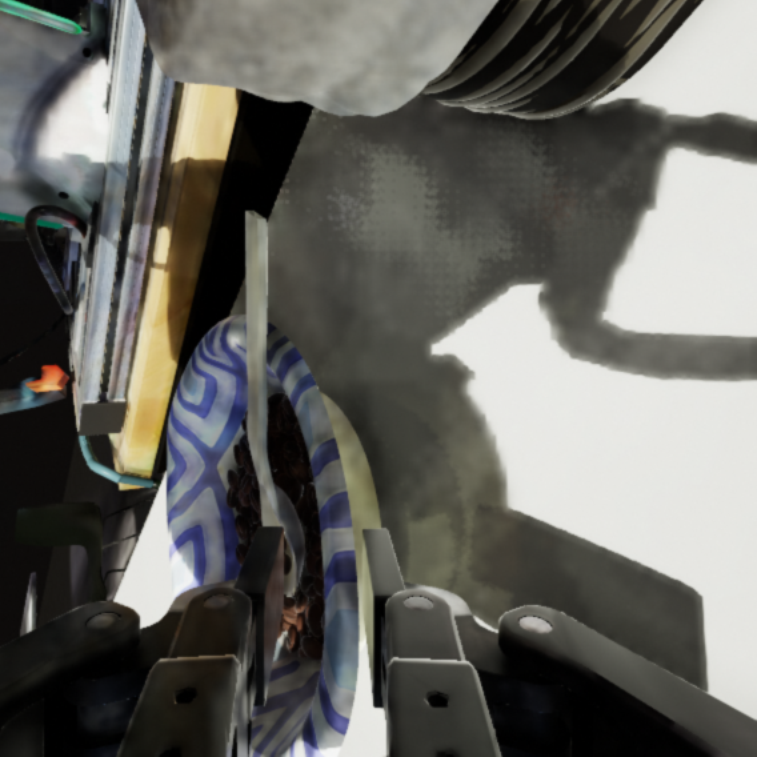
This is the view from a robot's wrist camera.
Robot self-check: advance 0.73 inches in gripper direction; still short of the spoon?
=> no
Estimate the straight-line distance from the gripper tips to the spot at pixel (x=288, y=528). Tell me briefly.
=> Looks like 1.7 inches.
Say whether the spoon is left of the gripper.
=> yes
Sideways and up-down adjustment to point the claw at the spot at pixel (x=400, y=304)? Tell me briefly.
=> It needs 1.0 inches to the right and 2.8 inches up.
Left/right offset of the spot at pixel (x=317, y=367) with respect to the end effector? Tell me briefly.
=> Best guess: 0.1 inches to the left.
